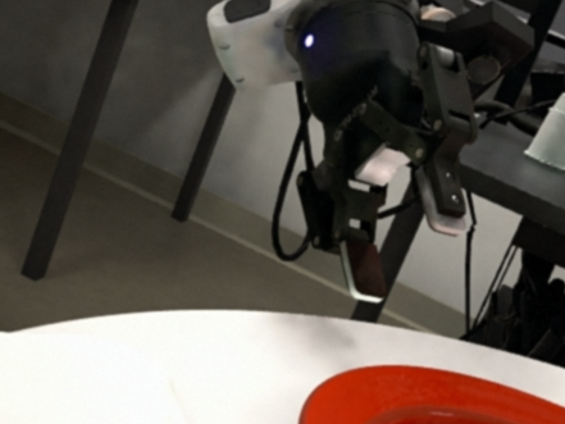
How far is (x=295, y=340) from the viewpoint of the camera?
595 millimetres

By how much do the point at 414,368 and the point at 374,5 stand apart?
0.22 metres

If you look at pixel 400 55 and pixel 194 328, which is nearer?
pixel 194 328

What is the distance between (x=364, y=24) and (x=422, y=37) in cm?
6.1

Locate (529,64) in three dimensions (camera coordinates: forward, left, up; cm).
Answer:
(119.7, -27.3, 16.3)

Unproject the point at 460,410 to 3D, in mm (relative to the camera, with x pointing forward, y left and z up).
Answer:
(541, -89, -100)

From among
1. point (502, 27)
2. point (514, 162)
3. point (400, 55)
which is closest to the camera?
point (400, 55)

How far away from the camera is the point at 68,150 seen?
7.534 ft

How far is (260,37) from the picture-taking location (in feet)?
2.23

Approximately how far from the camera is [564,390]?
2.241 ft

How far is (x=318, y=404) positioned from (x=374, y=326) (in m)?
0.20

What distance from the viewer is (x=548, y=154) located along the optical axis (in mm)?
1018

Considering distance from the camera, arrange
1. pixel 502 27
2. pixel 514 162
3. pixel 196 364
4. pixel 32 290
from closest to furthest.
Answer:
pixel 196 364 → pixel 502 27 → pixel 514 162 → pixel 32 290

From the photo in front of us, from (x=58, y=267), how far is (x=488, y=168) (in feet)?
5.73

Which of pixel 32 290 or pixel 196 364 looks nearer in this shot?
pixel 196 364

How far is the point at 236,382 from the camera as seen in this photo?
0.52 metres

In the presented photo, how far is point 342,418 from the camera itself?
0.47 metres

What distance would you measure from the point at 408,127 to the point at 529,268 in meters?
0.47

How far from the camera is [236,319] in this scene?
0.59m

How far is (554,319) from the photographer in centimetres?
107.4

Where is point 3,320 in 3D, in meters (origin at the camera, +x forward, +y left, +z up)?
(2.144, 0.545, -0.213)

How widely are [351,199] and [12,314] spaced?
1.67 metres

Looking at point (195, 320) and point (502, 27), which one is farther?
point (502, 27)
